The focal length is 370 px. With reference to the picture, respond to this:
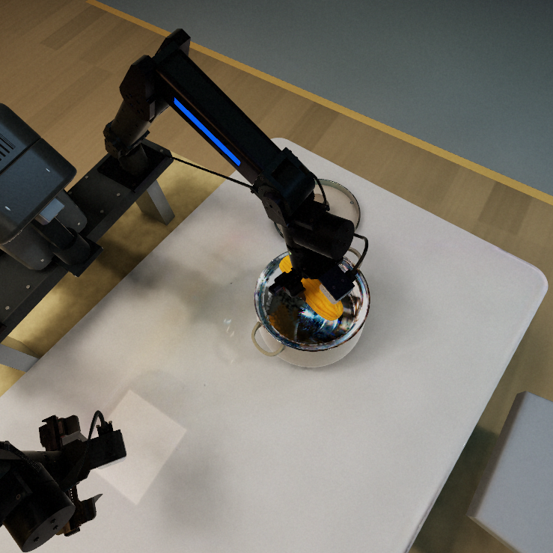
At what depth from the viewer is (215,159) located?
2178 mm

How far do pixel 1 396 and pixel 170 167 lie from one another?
2.530 ft

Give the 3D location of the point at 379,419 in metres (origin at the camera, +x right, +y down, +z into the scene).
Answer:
(0.221, 0.306, 0.773)

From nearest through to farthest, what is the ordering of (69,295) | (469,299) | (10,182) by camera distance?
1. (10,182)
2. (469,299)
3. (69,295)

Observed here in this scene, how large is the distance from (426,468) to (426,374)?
0.192 m

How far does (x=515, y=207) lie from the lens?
1.905m

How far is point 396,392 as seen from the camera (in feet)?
2.616

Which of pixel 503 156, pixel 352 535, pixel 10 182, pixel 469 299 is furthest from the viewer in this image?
pixel 503 156

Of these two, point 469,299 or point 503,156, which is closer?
point 469,299

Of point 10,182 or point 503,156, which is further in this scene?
point 503,156

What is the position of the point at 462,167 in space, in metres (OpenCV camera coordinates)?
(1.018, -0.595, 2.050)

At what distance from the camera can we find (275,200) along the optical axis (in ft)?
1.687

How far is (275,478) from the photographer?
2.394 ft

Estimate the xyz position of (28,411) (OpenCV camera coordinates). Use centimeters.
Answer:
(-56.3, 30.7, 81.9)

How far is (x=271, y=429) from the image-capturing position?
0.775 metres

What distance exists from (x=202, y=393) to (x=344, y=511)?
1.235 feet

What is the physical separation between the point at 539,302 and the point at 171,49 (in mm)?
928

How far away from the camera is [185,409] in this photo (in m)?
0.803

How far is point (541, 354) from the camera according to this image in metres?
1.547

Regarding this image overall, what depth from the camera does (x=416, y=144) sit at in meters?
2.144

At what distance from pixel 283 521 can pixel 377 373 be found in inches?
14.02

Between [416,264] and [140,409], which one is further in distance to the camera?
[416,264]

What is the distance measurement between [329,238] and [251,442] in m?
0.488
